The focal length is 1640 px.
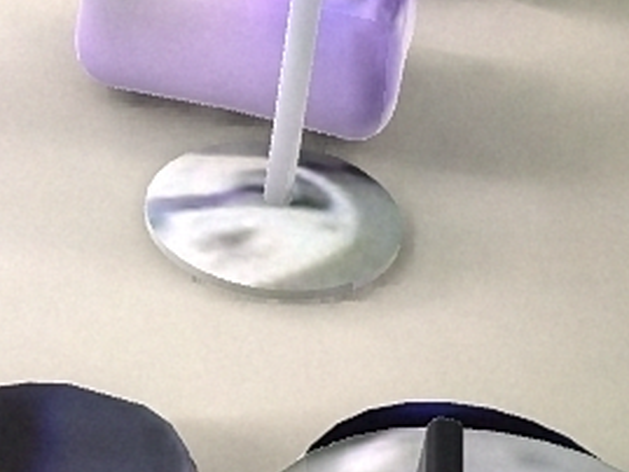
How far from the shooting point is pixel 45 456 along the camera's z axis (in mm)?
415

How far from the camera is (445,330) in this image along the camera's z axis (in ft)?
1.707

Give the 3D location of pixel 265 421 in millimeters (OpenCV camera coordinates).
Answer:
(-14, 53, 477)

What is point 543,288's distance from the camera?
545mm

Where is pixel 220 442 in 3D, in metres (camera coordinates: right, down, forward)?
(-0.026, 0.058, 0.468)

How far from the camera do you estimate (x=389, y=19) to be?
56.7 cm

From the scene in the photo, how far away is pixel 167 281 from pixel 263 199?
0.154 ft

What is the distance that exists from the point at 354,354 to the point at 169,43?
143 millimetres

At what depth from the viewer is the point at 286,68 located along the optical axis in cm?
51.7

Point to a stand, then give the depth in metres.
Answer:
(220,192), 0.551 metres

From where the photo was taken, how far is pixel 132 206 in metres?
0.552

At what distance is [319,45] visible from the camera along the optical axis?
566 mm

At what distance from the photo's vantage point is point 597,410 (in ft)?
1.636

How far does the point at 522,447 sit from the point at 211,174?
0.683ft
